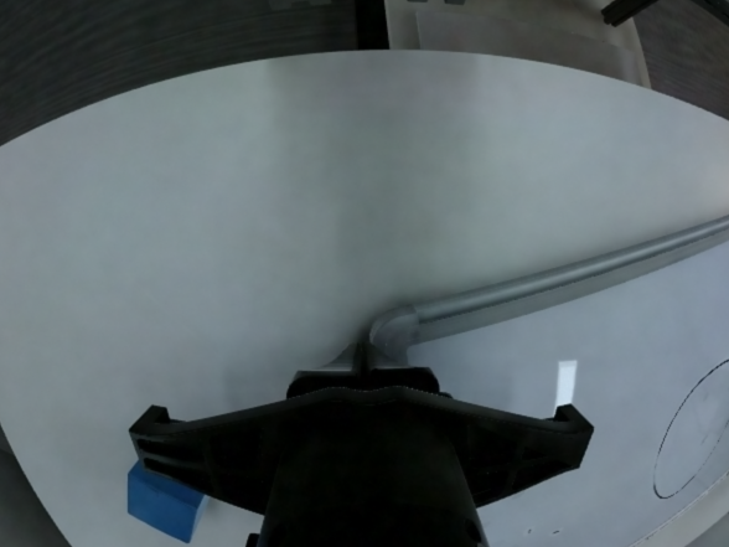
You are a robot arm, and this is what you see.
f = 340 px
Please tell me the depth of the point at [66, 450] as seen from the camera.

20.3 cm

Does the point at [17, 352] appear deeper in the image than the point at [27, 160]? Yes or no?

yes

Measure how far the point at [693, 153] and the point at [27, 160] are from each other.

52.4 cm

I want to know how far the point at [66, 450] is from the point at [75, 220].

22.2 cm

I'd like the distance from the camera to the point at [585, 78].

16.6 cm

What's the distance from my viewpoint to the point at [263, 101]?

16.5 cm

